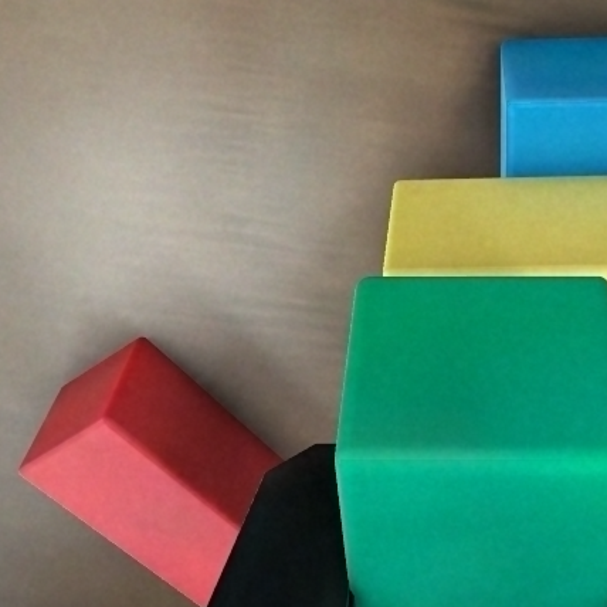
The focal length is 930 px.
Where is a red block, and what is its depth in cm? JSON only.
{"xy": [142, 409], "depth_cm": 20.7}
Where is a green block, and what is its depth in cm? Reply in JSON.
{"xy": [437, 433], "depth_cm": 8.9}
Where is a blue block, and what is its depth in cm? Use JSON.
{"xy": [577, 80], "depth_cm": 15.9}
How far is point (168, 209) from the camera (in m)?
0.200
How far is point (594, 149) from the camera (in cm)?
15.7
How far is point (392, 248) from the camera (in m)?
0.142
